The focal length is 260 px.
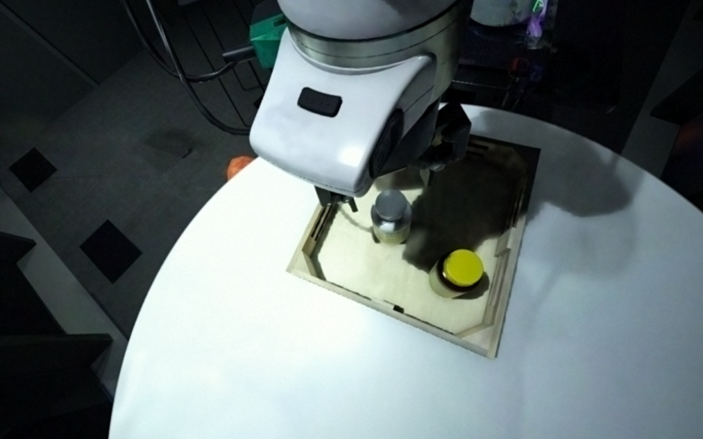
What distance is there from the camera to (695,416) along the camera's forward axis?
0.300m

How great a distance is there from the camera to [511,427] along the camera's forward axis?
12.63 inches

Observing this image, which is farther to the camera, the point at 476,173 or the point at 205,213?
the point at 205,213

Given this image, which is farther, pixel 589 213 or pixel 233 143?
pixel 233 143

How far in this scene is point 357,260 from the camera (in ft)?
1.377

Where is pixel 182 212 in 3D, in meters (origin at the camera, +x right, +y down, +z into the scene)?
(-1.158, -0.048, 1.792)

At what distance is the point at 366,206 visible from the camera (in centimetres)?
45.1

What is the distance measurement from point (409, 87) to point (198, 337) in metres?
0.475

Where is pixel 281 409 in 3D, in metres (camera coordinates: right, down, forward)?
(-0.097, 0.264, 0.364)

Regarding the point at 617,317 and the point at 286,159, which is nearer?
the point at 286,159

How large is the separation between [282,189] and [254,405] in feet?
1.124

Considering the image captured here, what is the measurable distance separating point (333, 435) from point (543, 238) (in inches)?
15.99

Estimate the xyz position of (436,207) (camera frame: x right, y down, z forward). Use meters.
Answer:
(0.140, -0.020, 0.431)

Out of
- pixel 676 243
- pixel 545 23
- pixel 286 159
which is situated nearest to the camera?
pixel 286 159

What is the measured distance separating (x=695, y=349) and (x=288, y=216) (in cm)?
57.8

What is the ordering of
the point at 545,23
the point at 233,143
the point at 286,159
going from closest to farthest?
the point at 286,159
the point at 545,23
the point at 233,143

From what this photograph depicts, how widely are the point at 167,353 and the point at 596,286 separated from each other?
0.642 m

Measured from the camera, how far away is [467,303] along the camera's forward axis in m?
0.374

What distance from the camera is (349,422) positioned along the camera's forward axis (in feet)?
1.139

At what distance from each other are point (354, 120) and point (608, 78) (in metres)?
0.774

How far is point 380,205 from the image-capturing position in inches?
13.18

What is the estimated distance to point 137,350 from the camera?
0.424m

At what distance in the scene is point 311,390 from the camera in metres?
0.367
